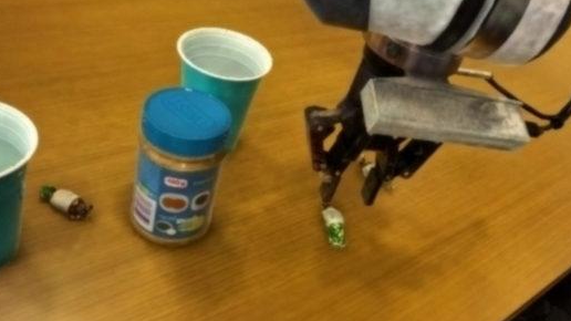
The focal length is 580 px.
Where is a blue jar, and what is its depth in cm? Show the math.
Position in the image: (158, 185)
Edges: (135, 183), (214, 197)
Span in pixels = √((214 - 135)² + (197 - 183)²) = 80 px
Actual span ≈ 7.0 cm
Depth = focal length × actual span / span in pixels = 580 × 7.0 / 80 = 50.8 cm
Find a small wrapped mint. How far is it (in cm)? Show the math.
Position in the image: (63, 200)
Edges: (44, 185), (88, 216)
Span in pixels = √((88 - 44)² + (216 - 185)²) = 54 px
Actual span ≈ 5.2 cm
Depth = focal length × actual span / span in pixels = 580 × 5.2 / 54 = 55.9 cm
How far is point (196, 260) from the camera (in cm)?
54.3
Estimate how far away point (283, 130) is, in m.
0.73
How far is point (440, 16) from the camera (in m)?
0.33
